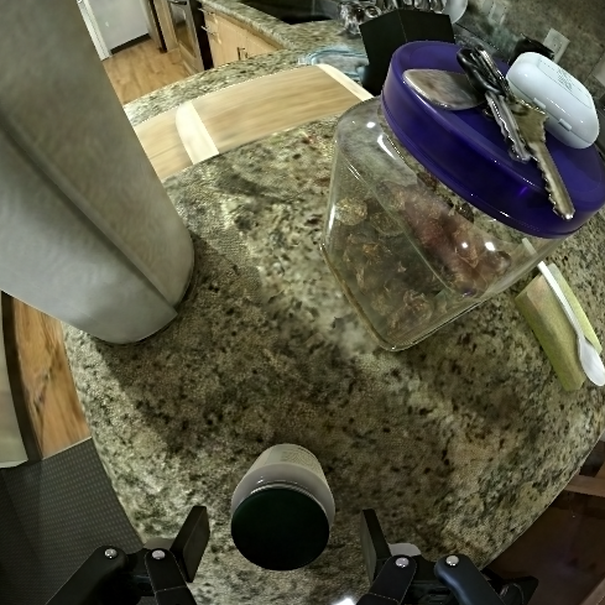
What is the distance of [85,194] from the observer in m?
0.106

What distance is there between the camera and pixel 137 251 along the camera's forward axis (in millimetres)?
161

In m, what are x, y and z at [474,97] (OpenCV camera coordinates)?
(0.061, -0.073, 0.077)

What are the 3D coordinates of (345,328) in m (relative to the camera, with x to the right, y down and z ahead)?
(0.034, 0.020, 0.231)

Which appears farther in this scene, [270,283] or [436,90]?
[270,283]

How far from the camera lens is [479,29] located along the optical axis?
56.2 centimetres

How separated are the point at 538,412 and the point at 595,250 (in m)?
0.262

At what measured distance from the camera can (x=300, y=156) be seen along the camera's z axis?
0.291 m

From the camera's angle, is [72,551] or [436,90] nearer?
[436,90]

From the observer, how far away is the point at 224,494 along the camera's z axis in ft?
0.612

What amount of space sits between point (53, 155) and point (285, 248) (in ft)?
0.632

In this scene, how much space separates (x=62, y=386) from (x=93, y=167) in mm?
1541

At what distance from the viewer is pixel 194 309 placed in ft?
0.766

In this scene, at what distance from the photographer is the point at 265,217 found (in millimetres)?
264

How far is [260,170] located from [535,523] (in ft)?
5.055

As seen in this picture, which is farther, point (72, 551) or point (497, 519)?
point (72, 551)

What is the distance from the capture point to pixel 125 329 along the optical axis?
197 mm
